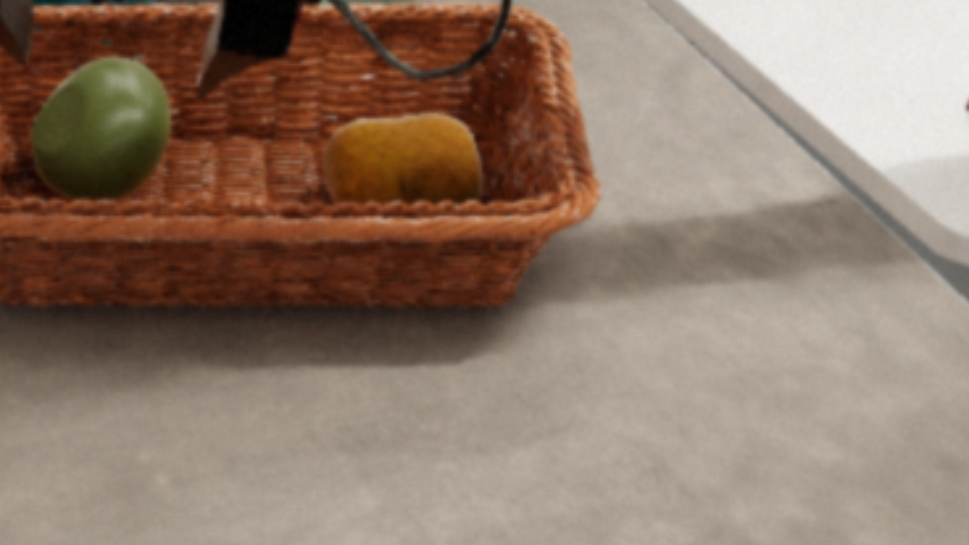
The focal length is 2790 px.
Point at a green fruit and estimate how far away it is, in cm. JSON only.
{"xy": [80, 125], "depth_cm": 123.8}
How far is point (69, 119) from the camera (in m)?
1.245
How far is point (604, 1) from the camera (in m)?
1.471
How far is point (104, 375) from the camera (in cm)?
116.4
